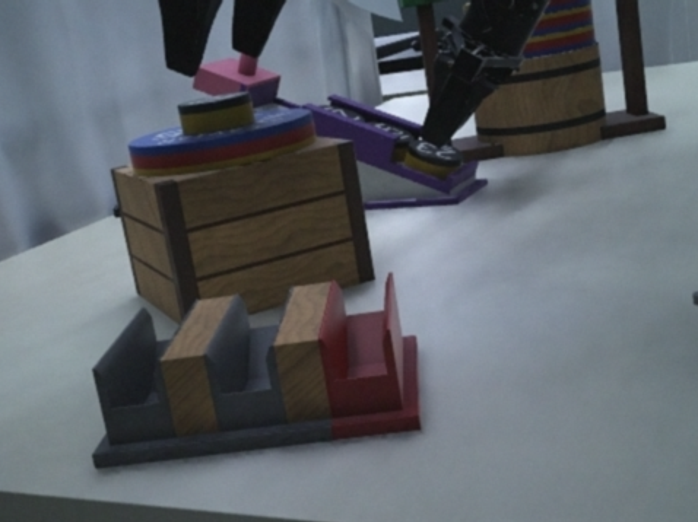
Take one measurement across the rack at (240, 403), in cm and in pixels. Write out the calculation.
Actual size ≈ 16.5 cm
Edges: (96, 388), (417, 350)
Size in the image = sqrt((417 - 96)^2 + (388 - 350)^2) = 323 px
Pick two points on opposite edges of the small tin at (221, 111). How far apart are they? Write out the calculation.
Actual size ≈ 4.9 cm
Edges: (180, 120), (252, 106)
Size in the image = sqrt((252 - 180)^2 + (120 - 106)^2) = 73 px
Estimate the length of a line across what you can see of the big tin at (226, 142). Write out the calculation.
Actual size ≈ 12.3 cm
Edges: (131, 160), (313, 126)
Size in the image = sqrt((313 - 131)^2 + (160 - 126)^2) = 185 px
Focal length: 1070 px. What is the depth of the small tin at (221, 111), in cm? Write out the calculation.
Depth = focal length * actual size / size in the image = 1070 * 4.9 / 73 = 71.8 cm
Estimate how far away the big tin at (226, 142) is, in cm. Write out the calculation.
Depth = focal length * actual size / size in the image = 1070 * 12.3 / 185 = 71.1 cm
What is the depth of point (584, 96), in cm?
106.7
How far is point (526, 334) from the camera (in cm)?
56.6
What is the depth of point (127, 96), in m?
1.219
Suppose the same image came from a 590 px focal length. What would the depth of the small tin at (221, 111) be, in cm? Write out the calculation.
Depth = focal length * actual size / size in the image = 590 * 4.9 / 73 = 39.6 cm
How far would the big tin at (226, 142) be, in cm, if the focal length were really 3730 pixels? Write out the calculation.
Depth = focal length * actual size / size in the image = 3730 * 12.3 / 185 = 248.0 cm
